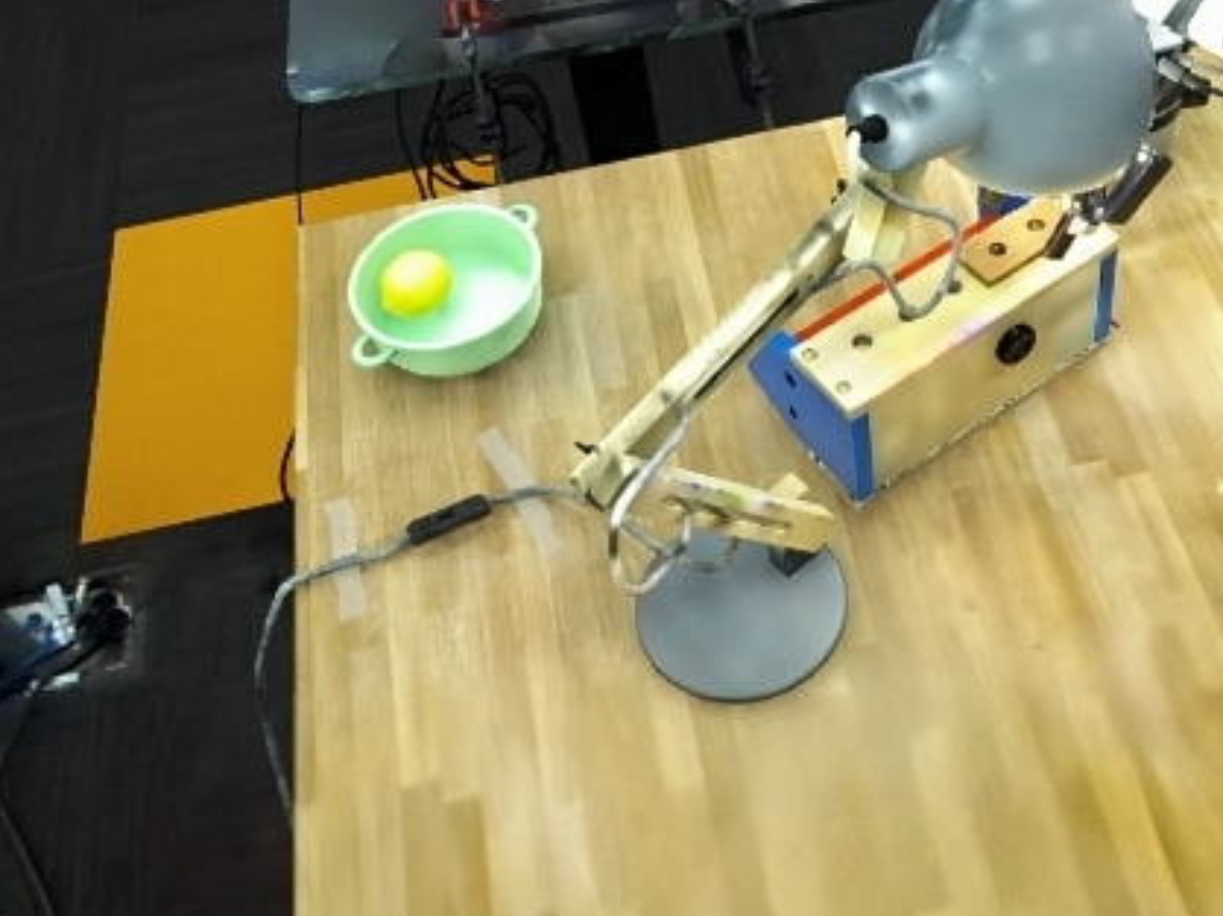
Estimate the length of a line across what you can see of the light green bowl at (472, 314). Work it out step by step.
Physical span ≈ 15.7 cm
Opposite edges: (348, 289), (541, 289)
Span in pixels = 541 − 348 = 193 px
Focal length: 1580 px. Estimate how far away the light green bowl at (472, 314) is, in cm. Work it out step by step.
Distance from the camera = focal length × physical span / span in pixels = 1580 × 15.7 / 193 = 128.5 cm
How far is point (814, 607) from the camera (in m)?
1.092
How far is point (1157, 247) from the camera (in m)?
1.296
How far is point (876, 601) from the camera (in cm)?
110.0
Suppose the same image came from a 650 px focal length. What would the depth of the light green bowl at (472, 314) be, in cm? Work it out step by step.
Distance from the camera = focal length × physical span / span in pixels = 650 × 15.7 / 193 = 52.9 cm
